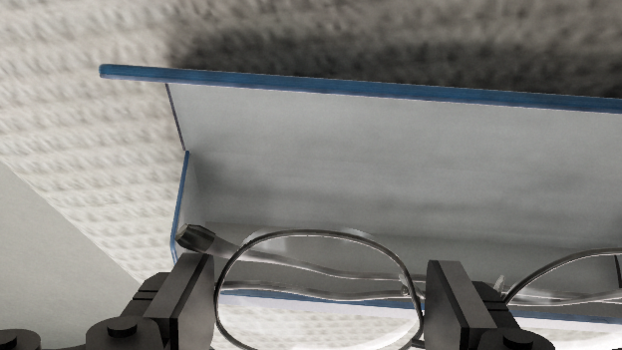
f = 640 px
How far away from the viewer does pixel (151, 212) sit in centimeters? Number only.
24.5
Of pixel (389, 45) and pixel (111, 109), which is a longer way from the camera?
pixel (111, 109)
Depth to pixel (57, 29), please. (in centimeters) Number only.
16.0
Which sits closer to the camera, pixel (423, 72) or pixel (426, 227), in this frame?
pixel (423, 72)
